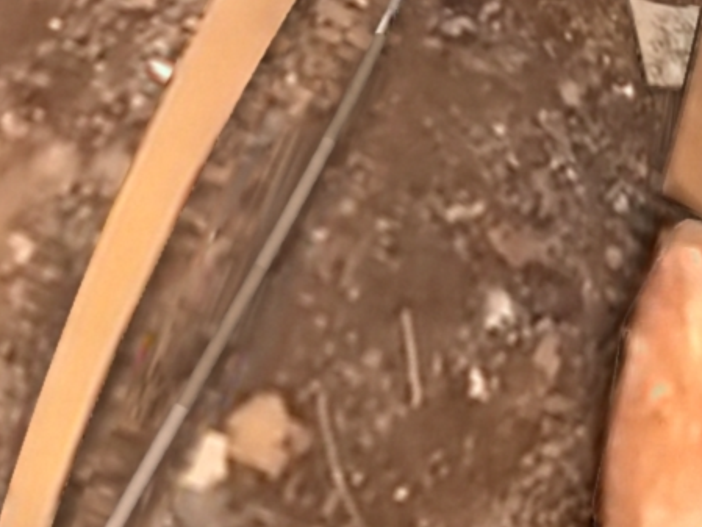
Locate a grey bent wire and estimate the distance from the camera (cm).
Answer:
[163, 444], 13.9 cm

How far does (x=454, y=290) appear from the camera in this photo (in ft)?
0.568

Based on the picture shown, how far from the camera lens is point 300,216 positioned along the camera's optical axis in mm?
164

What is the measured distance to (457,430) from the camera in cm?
16.6

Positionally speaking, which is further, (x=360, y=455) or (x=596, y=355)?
(x=596, y=355)

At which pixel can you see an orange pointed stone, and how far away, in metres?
[699, 315], 0.169 metres

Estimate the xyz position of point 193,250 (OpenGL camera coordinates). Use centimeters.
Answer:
(-3.7, 0.3, -15.3)

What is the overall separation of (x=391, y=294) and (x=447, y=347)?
2.0cm

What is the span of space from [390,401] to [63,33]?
12.6 cm

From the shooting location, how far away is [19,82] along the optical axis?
147 mm

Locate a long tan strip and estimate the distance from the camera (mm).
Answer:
(89, 343), 139 mm

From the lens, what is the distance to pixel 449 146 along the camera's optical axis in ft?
0.595

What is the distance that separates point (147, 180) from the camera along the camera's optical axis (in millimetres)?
151

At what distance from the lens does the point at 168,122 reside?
0.508 ft

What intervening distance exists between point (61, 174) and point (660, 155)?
0.187 metres

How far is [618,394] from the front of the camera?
174mm

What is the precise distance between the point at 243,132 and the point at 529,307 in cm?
9.1

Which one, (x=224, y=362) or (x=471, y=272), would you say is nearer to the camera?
(x=224, y=362)

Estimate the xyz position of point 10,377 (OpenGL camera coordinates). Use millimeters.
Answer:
(-77, -25, -134)
